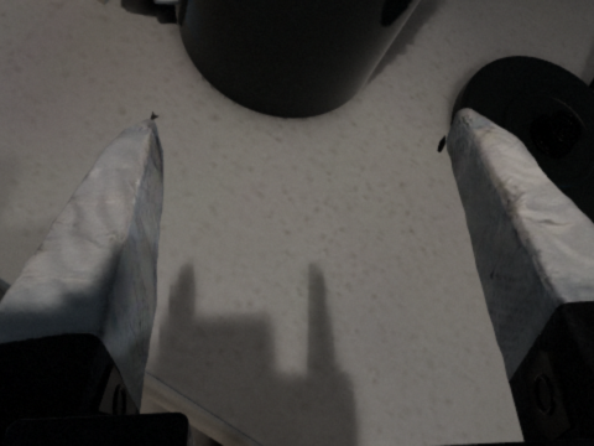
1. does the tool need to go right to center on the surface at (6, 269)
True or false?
false
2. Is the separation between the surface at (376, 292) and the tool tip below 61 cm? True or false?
true
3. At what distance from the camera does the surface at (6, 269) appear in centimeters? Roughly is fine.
30
